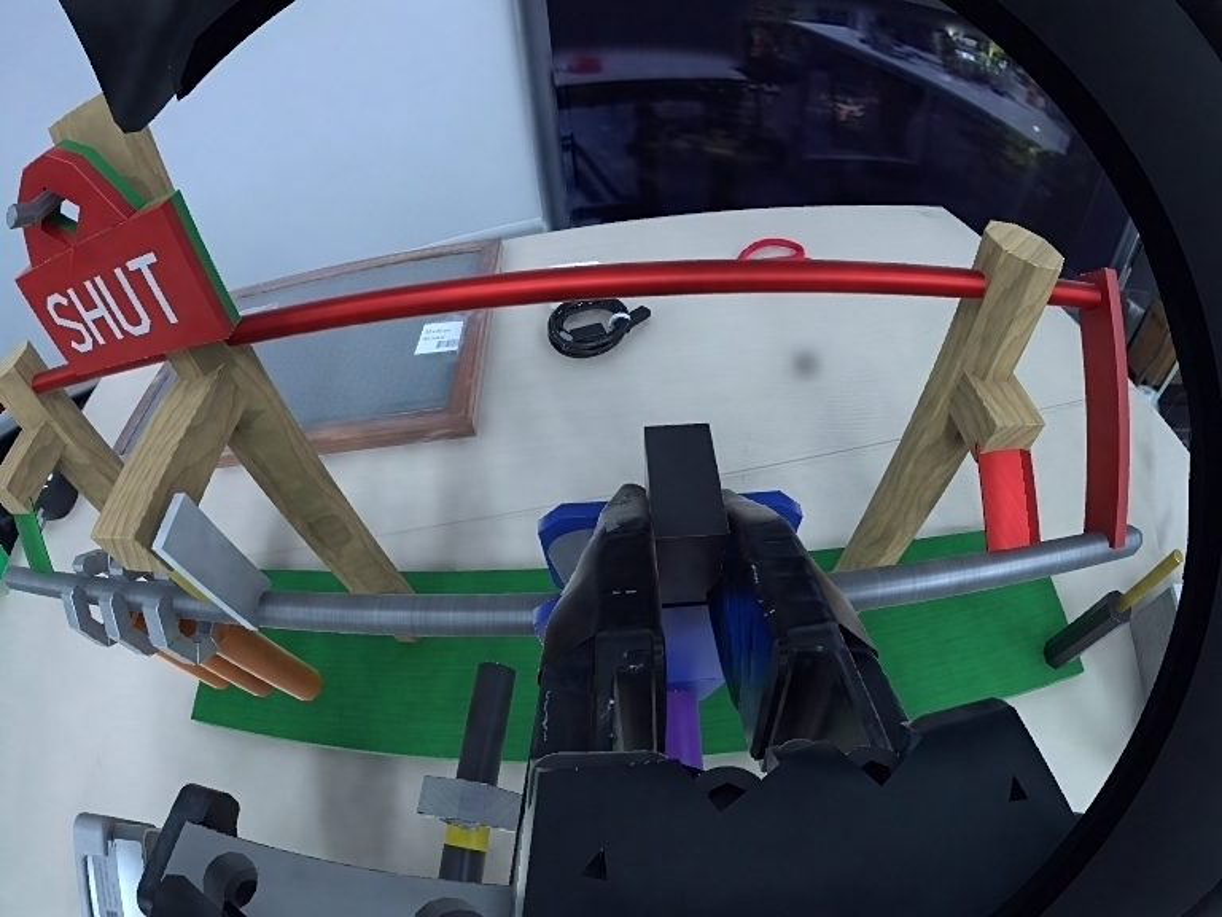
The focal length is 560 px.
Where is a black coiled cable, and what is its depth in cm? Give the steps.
Position in the image: (565, 341)
Endpoints: (547, 328), (632, 328)
Apparent span = 632 - 547 = 85 px
Physical span: about 6.7 cm
Depth = focal length * physical span / apparent span = 560 * 6.7 / 85 = 44.1 cm
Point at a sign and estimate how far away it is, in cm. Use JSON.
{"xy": [128, 282], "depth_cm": 8.8}
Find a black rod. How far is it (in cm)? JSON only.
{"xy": [463, 815], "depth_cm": 10.4}
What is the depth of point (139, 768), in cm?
22.1
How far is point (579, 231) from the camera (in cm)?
56.5
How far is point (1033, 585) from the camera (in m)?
0.264
